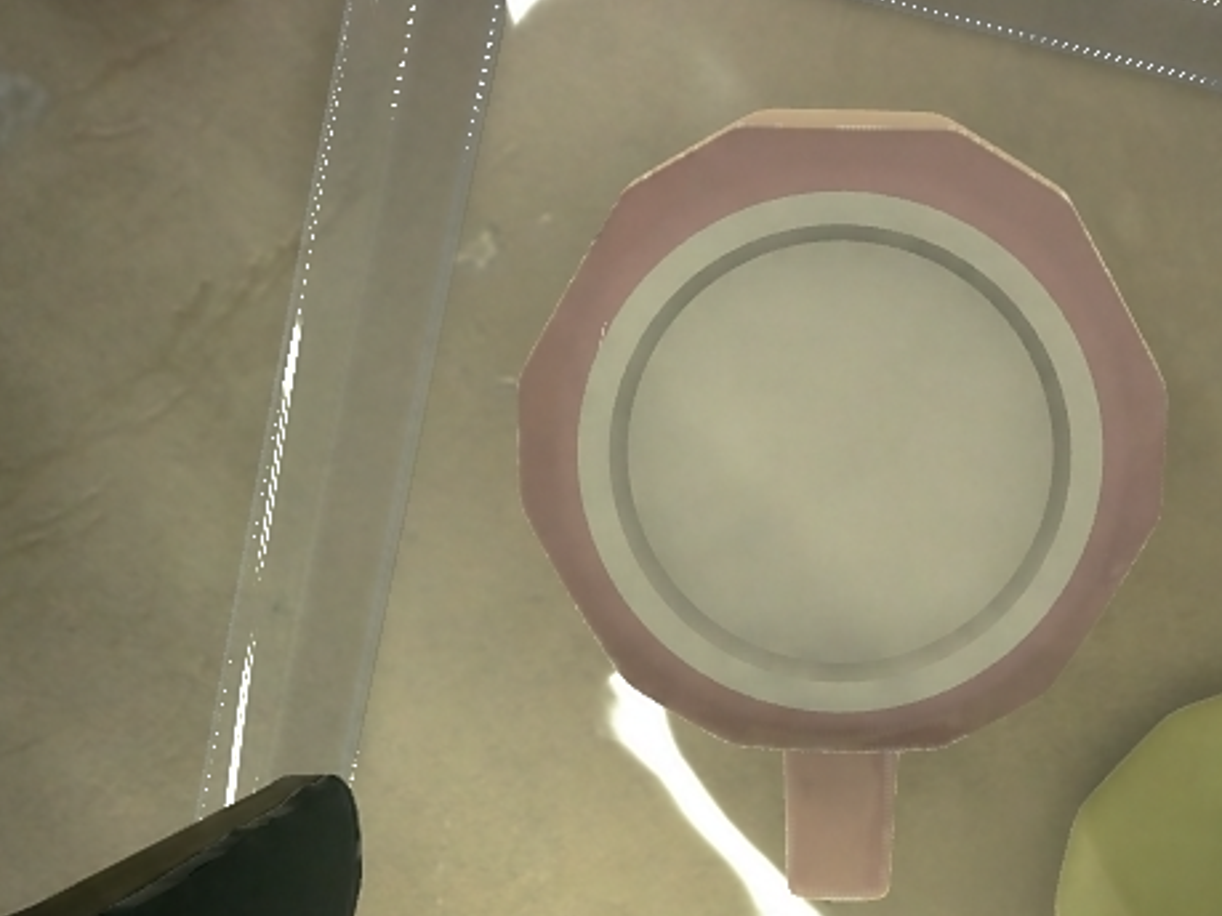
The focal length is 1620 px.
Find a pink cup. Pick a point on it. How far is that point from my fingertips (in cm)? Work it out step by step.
Where the fingertips would meet: pixel (841, 750), depth ≈ 14.1 cm
Pink cup: pixel (823, 358), depth ≈ 16.6 cm
Ahead = object depth - fingertip depth = 16.6 - 14.1 = 2.5 cm
Right of the fingertips ≈ -0.2 cm
Down from the fingertips ≈ -3.7 cm
Total distance = √(ahead² + right² + down²) = √(2.5² + (-0.2)² + (-3.7)²) = 4.5 cm
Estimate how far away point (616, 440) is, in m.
0.166
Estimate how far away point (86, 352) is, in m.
0.283
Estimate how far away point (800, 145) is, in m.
0.165
